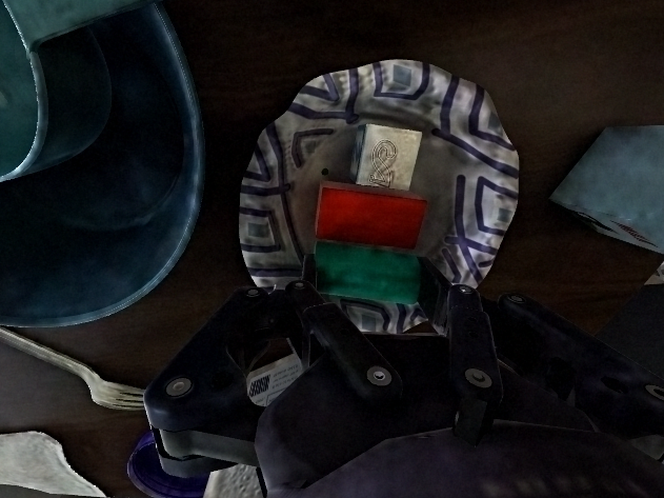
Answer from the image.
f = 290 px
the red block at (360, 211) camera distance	16 centimeters
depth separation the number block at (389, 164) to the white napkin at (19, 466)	9 centimeters
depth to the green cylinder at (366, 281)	16 centimeters
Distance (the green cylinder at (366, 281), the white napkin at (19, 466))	36 centimeters
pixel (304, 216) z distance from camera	19 centimeters
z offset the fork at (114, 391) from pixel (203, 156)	10 centimeters
